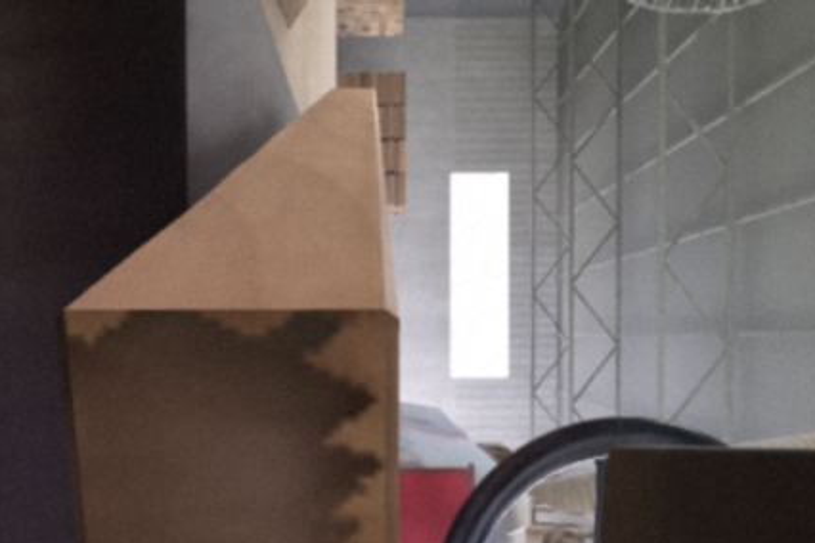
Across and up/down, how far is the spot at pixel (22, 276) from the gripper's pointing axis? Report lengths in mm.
73 mm left, 13 mm down
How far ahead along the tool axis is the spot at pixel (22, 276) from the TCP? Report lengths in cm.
16.2 cm
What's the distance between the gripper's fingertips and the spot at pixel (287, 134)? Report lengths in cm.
13.8 cm
